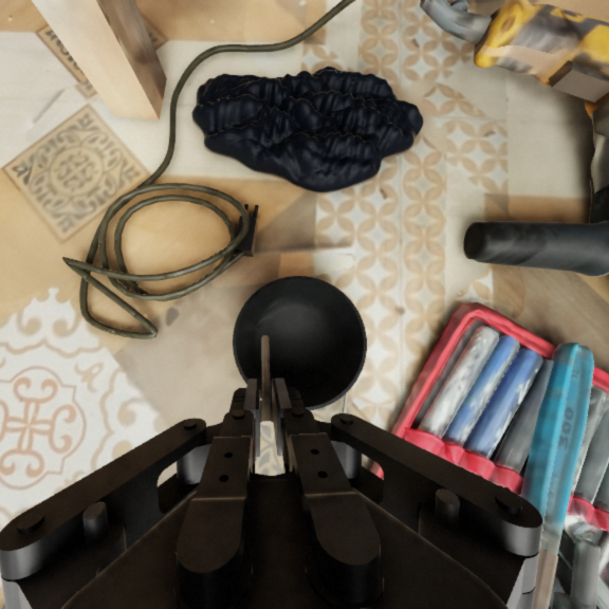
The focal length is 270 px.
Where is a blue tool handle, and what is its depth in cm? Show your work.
Location: (509, 404)
Edges: (475, 453), (534, 352)
Apparent size = √((534 − 475)² + (453 − 352)²) = 117 px
True size ≈ 9.8 cm
Depth = focal length × true size ÷ apparent size = 270 × 9.8 ÷ 117 = 22.6 cm
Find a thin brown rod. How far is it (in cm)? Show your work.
Location: (265, 400)
Edges: (266, 335), (266, 424)
Apparent size = 424 − 335 = 89 px
True size ≈ 5.6 cm
Depth = focal length × true size ÷ apparent size = 270 × 5.6 ÷ 89 = 17.0 cm
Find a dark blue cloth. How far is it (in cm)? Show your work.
Location: (355, 132)
Edges: (204, 139), (423, 121)
Apparent size = √((423 − 204)² + (139 − 121)²) = 220 px
True size ≈ 21.5 cm
Depth = focal length × true size ÷ apparent size = 270 × 21.5 ÷ 220 = 26.4 cm
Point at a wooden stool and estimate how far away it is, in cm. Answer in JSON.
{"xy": [122, 47], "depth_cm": 21.6}
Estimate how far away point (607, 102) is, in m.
0.237
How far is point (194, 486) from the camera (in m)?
0.099
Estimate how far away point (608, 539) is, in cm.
21.2
